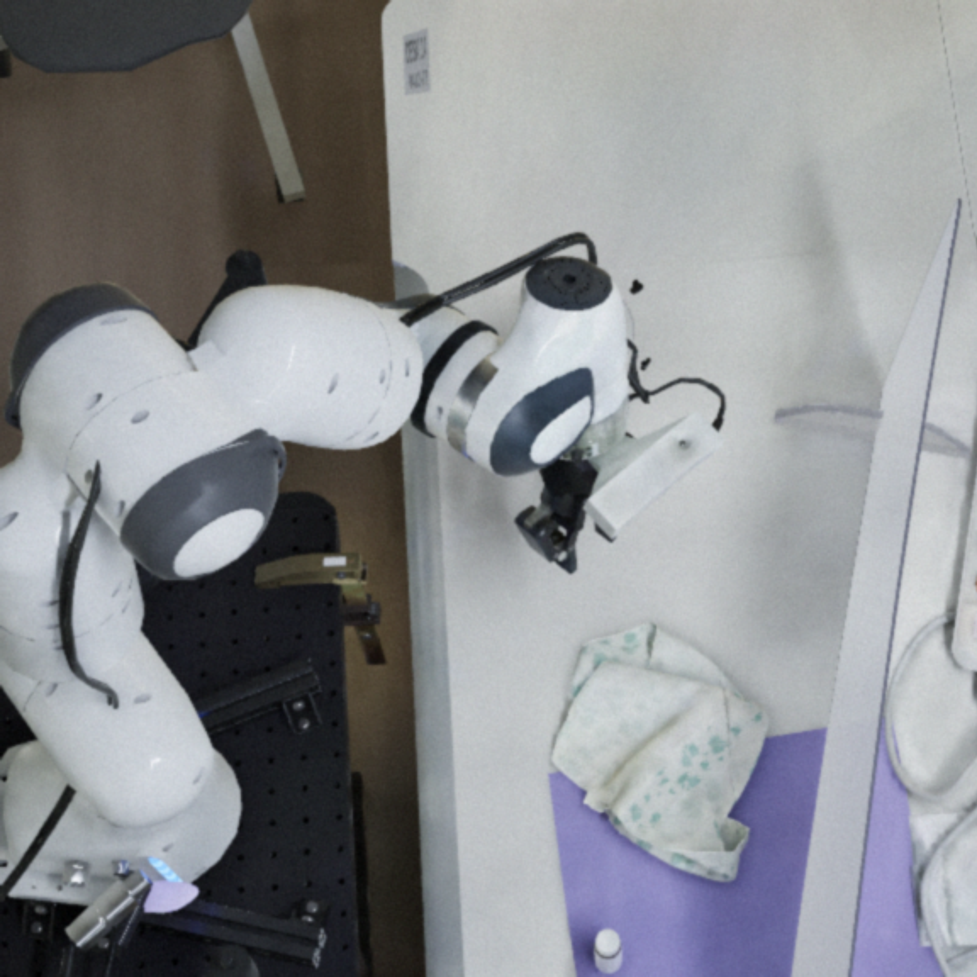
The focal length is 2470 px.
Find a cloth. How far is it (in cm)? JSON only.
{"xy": [681, 794], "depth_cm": 226.3}
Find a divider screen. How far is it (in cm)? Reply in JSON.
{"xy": [862, 647], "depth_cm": 210.8}
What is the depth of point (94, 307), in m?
1.63
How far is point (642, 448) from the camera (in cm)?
206.3
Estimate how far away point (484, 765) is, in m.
2.29
